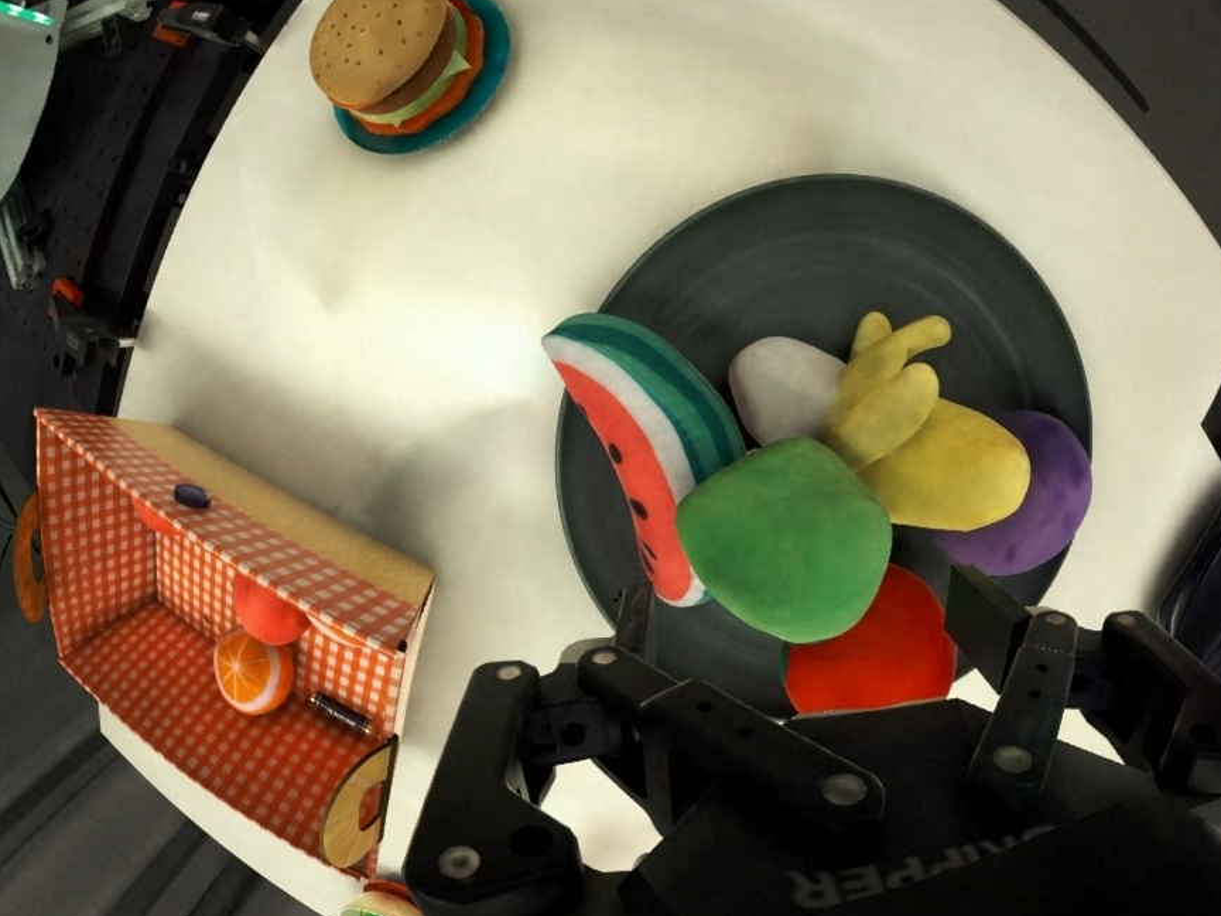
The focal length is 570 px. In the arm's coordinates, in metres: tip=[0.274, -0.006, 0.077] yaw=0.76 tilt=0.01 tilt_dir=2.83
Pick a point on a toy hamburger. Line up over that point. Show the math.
Toy hamburger: at (356, 69)
Where the gripper would land: (774, 531)
Gap right in the image: about -0.159 m
Gap up in the image: about 0.198 m
Image right, in the arm's axes = (cos(yaw), sin(yaw)) = (cos(0.76), sin(0.76)) = (0.725, 0.689)
Image up, in the arm's axes = (-sin(yaw), cos(yaw)) = (-0.689, 0.725)
Move = gap right * image right + gap up * image up = -0.159 * (0.725, 0.689) + 0.198 * (-0.689, 0.725) = (-0.252, 0.034) m
Goal = tip + move = (0.274, -0.006) + (-0.252, 0.034) = (0.022, 0.028) m
Distance to move = sqrt((-0.252)^2 + 0.034^2) = 0.254 m
Lined up to begin with (within 0.02 m)? 0.254 >= 0.02, so no
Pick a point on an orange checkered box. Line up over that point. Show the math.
Orange checkered box: at (318, 773)
Where the gripper would land: (774, 531)
Gap right in the image: about -0.255 m
Gap up in the image: about -0.151 m
Image right, in the arm's axes = (cos(yaw), sin(yaw)) = (cos(0.76), sin(0.76)) = (0.725, 0.689)
Image up, in the arm's axes = (-sin(yaw), cos(yaw)) = (-0.689, 0.725)
Move = gap right * image right + gap up * image up = -0.255 * (0.725, 0.689) + (-0.151) * (-0.689, 0.725) = (-0.081, -0.285) m
Goal = tip + move = (0.274, -0.006) + (-0.081, -0.285) = (0.193, -0.291) m
Distance to move = sqrt((-0.081)^2 + (-0.285)^2) = 0.296 m
Lined up to begin with (within 0.02 m)? 0.296 >= 0.02, so no
